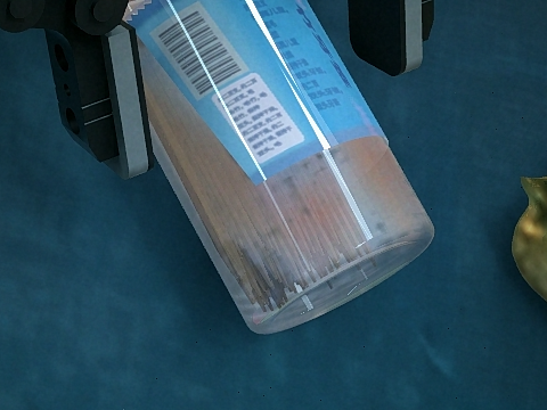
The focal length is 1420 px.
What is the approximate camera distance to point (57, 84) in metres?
0.319

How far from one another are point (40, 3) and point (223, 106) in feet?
0.183

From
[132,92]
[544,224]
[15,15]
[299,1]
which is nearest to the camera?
[15,15]

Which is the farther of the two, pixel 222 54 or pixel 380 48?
pixel 380 48

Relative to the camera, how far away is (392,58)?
0.356m

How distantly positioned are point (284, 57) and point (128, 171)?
0.046 meters

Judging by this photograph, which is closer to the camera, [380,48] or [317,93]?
[317,93]

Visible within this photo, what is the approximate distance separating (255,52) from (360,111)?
0.095 feet

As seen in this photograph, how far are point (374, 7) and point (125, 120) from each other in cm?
7.7

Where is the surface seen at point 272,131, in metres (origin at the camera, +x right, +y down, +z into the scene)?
(0.000, -0.017, 0.324)

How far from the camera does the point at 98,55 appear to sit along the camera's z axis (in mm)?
308

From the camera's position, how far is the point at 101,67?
0.309m

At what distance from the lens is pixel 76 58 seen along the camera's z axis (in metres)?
0.305

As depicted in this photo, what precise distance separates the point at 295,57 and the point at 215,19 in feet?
0.068

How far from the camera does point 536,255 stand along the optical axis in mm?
375

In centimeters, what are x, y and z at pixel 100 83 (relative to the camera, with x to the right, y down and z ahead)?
(-3.8, -2.7, 31.1)

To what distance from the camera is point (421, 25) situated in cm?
35.1

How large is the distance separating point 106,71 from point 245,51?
3.6cm

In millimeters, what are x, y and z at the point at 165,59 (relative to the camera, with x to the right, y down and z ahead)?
(-25, -34, 333)

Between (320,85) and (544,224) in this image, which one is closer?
(320,85)

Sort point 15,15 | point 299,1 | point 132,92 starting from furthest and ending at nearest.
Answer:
point 299,1 > point 132,92 > point 15,15

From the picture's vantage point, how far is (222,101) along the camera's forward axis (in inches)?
12.88

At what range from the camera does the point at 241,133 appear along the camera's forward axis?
1.067 ft
